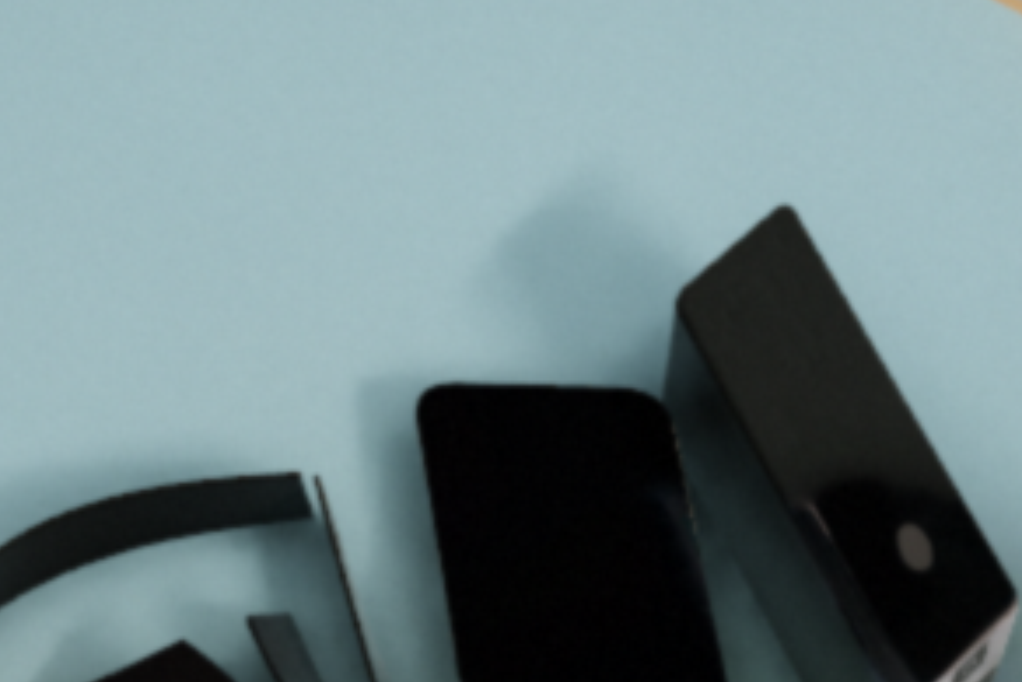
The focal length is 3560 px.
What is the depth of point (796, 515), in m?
1.01
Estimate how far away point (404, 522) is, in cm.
109.3
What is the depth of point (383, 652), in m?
1.07
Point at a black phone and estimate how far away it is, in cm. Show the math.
Location: (614, 582)
Edge pixels: (448, 622), (706, 579)
Size in the image = sqrt((706 - 448)**2 + (622 - 579)**2) = 262 px
Physical size ~ 7.7 cm
Depth = focal length * physical size / size in the image = 3560 * 7.7 / 262 = 104.6 cm
